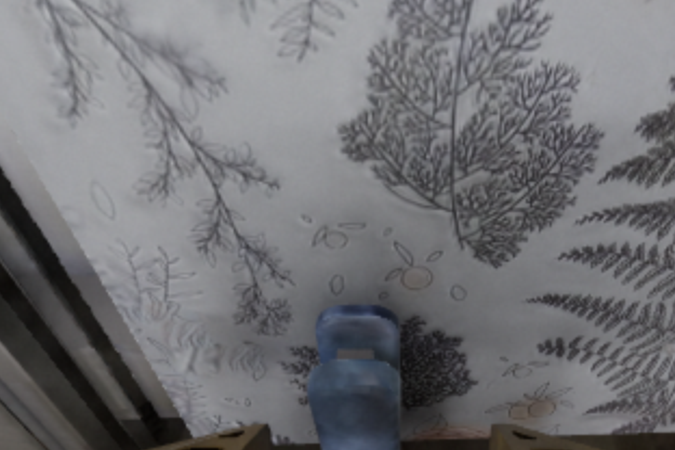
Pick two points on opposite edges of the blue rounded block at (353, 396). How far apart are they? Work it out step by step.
Real size ≈ 2.4 cm
Edge pixels: (307, 396), (400, 396)
Size in pixels = 400 - 307 = 93 px
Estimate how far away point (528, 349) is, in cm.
17.0
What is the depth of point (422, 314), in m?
0.159
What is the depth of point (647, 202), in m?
0.132
